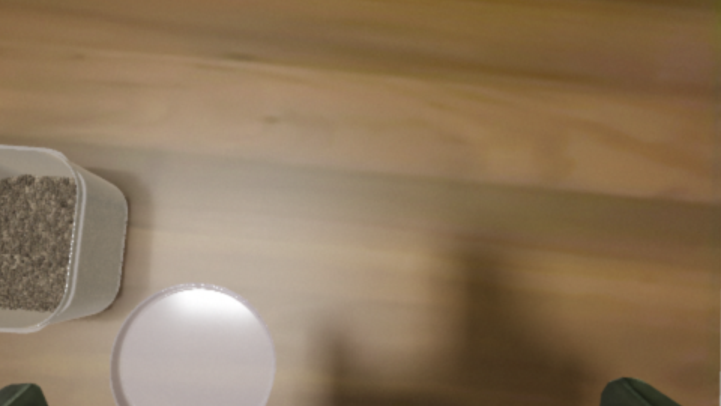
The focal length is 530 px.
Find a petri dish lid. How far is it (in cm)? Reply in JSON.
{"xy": [208, 354], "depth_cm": 30.6}
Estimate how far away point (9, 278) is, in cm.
30.2
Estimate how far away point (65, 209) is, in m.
0.305
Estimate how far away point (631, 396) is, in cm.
8.1
